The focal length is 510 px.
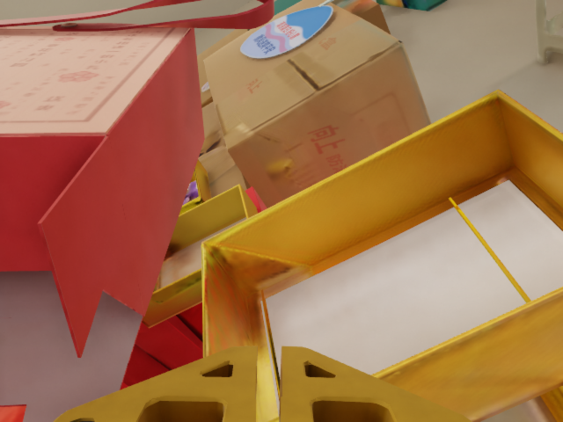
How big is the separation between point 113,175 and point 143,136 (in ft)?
0.09

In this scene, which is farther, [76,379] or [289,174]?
[289,174]

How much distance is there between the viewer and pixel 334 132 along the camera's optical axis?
80.0 centimetres

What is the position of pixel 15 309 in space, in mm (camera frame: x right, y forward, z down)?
(-75, 143, 28)

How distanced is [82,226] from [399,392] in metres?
0.07

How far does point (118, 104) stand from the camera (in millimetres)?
129

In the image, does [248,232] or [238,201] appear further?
[238,201]

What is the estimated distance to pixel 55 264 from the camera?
0.281 feet

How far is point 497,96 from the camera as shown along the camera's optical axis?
249mm

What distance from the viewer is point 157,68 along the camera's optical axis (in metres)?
0.16

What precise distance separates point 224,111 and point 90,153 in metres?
0.80

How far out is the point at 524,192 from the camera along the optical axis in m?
0.26

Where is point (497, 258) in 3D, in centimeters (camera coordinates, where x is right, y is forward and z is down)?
(10.0, 23.4, 2.2)

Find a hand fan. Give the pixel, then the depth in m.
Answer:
(308, 20), 1.025 m

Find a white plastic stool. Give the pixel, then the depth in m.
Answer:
[544, 40], 1.229 m

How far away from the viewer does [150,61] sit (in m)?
0.17

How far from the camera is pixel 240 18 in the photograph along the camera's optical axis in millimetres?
201

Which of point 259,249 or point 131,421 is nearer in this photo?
point 131,421

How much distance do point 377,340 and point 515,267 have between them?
0.230 feet
